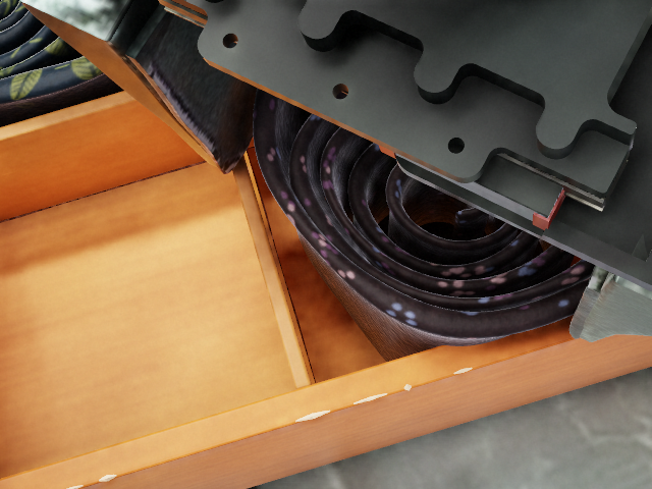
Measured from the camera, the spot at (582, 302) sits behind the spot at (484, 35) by 4.6cm.
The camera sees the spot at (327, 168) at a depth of 28.9cm.
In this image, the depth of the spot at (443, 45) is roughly 19.6cm.
